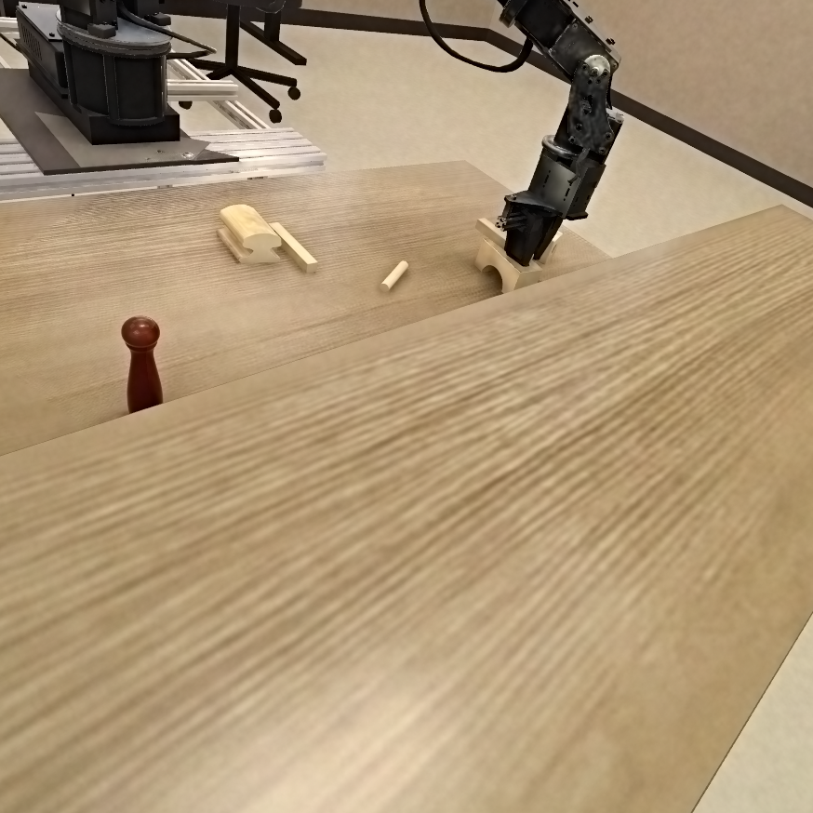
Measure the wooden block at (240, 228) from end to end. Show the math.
True size: about 6.0 cm
Opposite edges: (223, 209), (271, 262)
Size in pixels = sqrt((271 - 223)^2 + (262 - 209)^2) = 72 px
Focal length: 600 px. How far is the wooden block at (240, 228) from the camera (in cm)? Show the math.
Distance = focal length * true size / size in pixels = 600 * 6.0 / 72 = 50.0 cm
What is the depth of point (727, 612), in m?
0.191
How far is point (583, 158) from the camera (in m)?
0.475
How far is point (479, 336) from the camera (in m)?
0.272
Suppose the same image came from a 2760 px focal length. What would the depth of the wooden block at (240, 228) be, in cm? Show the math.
Distance = focal length * true size / size in pixels = 2760 * 6.0 / 72 = 230.0 cm
